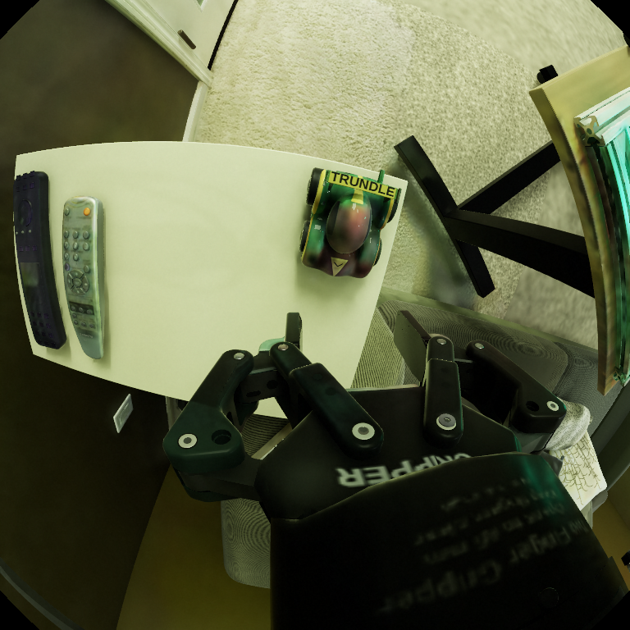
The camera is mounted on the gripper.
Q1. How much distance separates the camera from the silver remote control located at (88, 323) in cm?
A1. 22.4 centimetres.

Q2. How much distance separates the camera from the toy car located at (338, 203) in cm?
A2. 17.9 centimetres.

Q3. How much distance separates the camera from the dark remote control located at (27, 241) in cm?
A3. 18.6 centimetres.

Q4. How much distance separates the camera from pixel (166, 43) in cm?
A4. 38.7 centimetres.

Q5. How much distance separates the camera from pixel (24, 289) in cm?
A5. 20.5 centimetres.

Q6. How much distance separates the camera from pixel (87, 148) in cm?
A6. 17.7 centimetres.

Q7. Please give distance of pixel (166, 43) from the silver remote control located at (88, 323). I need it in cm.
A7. 66.8 centimetres.

